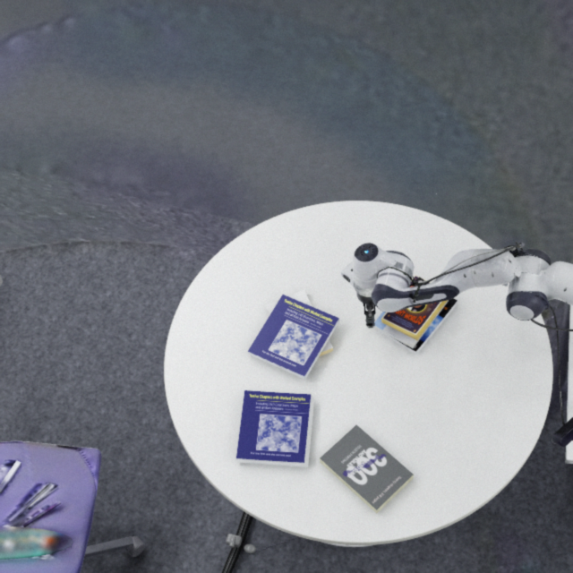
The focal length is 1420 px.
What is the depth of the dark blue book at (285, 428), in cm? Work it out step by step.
Physical span ≈ 21.4 cm
Edges: (240, 425), (311, 431)
Span in pixels = √((311 - 240)² + (431 - 425)²) = 71 px
Depth = focal length × physical span / span in pixels = 1420 × 21.4 / 71 = 428.0 cm
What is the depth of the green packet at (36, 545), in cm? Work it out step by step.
Physical span ≈ 8.8 cm
Edges: (36, 528), (36, 556)
Span in pixels = 556 - 528 = 28 px
Depth = focal length × physical span / span in pixels = 1420 × 8.8 / 28 = 446.3 cm
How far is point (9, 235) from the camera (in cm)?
560.5
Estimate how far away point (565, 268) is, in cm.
393.2
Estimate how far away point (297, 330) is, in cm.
441.2
